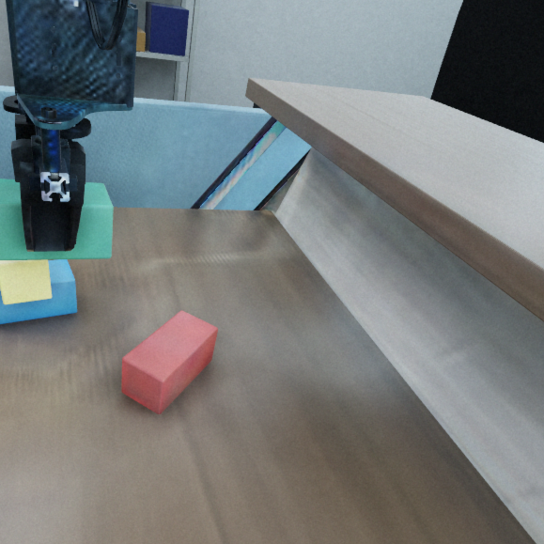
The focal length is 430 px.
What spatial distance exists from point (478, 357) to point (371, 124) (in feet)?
0.605

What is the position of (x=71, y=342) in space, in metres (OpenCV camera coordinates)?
(-0.135, 0.047, 0.264)

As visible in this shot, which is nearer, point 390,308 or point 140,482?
point 140,482

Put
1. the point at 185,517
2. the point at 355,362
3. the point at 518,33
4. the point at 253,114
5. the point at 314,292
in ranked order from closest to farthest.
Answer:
the point at 185,517 < the point at 355,362 < the point at 314,292 < the point at 253,114 < the point at 518,33

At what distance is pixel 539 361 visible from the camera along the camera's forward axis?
0.771ft

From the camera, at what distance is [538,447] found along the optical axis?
0.759 feet

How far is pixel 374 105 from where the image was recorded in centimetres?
42.3

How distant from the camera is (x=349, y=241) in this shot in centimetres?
38.1

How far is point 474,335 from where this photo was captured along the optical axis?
268mm

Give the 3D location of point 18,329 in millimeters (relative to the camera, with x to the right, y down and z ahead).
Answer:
(-173, 38, 262)

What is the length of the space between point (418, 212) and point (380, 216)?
111 millimetres

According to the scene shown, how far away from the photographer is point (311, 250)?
43.9cm

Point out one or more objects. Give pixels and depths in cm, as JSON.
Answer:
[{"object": "red block", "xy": [171, 347], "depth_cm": 24.2}]

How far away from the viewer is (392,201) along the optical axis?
0.836 ft

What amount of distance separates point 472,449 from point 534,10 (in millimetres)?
1178

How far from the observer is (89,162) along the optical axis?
1.988 ft

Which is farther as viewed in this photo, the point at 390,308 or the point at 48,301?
the point at 390,308

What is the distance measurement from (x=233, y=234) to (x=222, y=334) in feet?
0.545
